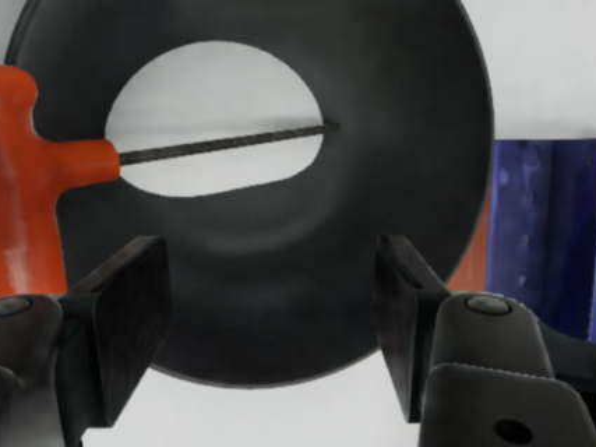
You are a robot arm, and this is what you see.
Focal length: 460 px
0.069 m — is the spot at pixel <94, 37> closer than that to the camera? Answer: No.
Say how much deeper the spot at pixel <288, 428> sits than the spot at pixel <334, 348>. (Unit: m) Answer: 0.056
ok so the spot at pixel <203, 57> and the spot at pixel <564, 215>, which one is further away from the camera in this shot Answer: spot at pixel <564, 215>
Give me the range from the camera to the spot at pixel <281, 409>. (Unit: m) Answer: 0.243
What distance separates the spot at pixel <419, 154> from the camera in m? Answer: 0.214
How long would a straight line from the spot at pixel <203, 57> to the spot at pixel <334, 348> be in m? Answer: 0.133
